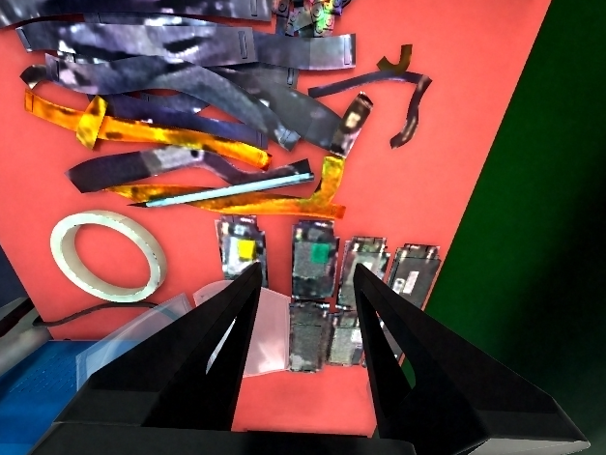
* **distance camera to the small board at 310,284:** 0.21 meters.
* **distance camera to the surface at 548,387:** 0.28 meters.
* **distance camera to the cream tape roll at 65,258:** 0.19 meters.
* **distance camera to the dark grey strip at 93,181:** 0.16 meters.
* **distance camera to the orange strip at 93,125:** 0.14 meters.
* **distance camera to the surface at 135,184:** 0.17 meters.
